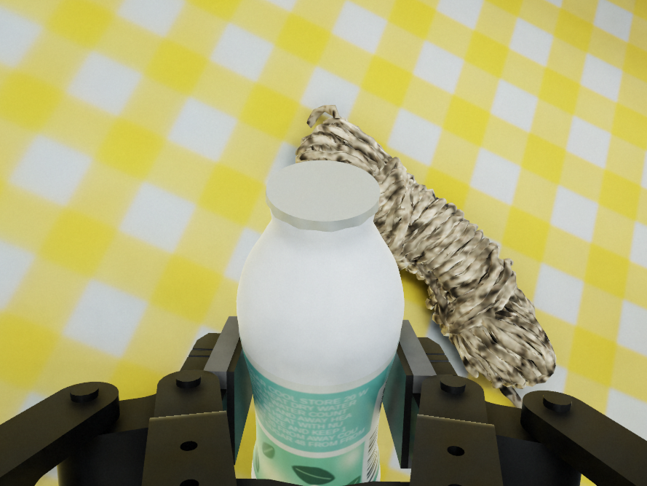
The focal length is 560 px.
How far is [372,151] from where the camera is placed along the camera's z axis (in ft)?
0.90

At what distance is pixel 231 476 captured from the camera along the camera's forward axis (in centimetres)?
7.4

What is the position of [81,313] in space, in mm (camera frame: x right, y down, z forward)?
(-111, 32, 255)

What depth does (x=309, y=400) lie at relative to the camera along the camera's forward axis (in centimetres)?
12.1

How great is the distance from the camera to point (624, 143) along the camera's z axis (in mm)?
372

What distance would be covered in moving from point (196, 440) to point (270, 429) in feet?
0.19

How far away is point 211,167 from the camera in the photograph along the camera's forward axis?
0.29 meters

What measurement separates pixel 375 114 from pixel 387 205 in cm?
8.0

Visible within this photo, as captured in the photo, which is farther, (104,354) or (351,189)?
(104,354)

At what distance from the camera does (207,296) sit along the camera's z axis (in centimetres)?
27.3

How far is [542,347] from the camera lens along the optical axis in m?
0.26

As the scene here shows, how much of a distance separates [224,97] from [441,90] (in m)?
0.14

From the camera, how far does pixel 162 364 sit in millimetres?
259

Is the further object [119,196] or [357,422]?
[119,196]

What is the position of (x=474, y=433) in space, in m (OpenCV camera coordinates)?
(0.023, 0.029, 0.086)

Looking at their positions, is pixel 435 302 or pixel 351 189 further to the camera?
pixel 435 302
